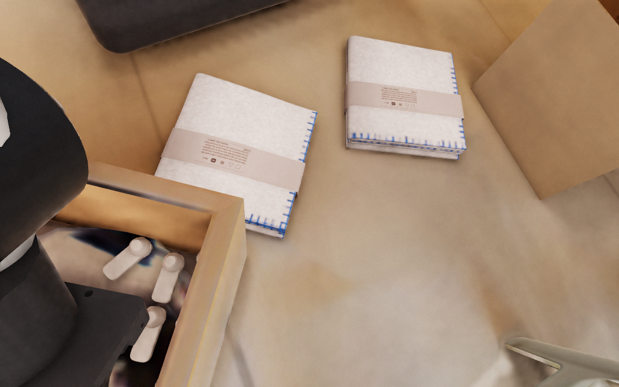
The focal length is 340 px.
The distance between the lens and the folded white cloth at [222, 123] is 43 cm.
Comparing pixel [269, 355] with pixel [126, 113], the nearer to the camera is pixel [269, 355].
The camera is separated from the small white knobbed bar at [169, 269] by 32 cm.
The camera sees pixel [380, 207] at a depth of 46 cm.
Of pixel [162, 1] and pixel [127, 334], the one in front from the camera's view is pixel [127, 334].
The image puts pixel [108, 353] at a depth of 15 cm.
